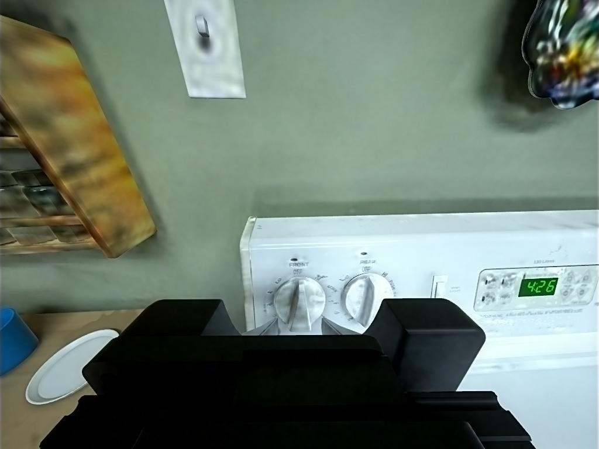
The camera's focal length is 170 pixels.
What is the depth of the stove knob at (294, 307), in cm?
17.3
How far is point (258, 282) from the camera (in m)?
0.180
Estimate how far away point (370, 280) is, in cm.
17.1
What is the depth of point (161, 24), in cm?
18.4
